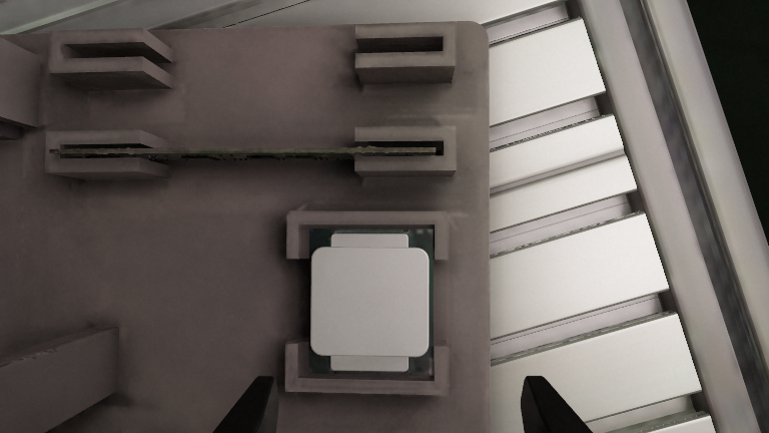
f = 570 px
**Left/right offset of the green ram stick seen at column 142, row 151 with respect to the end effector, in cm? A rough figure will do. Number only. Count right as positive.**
-9

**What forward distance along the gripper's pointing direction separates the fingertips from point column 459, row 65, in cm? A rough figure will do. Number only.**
12

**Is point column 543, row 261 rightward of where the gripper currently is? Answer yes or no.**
yes

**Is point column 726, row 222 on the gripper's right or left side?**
right

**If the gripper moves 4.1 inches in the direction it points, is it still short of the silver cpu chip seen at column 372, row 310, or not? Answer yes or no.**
no

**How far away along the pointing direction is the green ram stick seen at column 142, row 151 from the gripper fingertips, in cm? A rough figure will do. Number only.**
8

